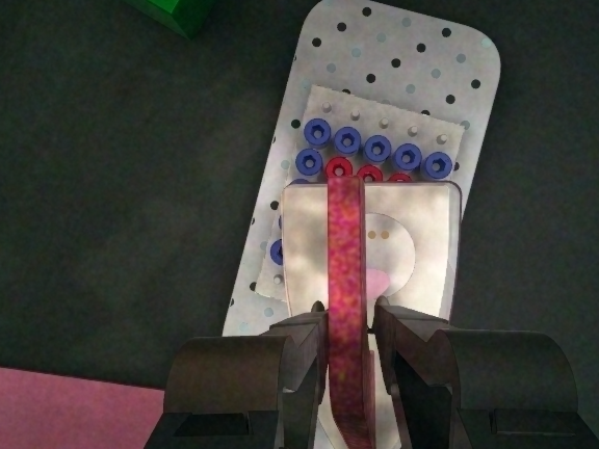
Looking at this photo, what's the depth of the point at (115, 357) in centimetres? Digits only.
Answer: 30
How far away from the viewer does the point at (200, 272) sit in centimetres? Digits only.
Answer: 29
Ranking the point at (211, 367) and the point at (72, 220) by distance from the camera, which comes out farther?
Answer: point at (72, 220)
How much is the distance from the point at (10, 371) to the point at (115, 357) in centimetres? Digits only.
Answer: 6
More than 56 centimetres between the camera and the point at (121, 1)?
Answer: No.
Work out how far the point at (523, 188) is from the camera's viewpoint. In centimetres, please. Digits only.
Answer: 28
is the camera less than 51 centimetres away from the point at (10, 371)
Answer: Yes.
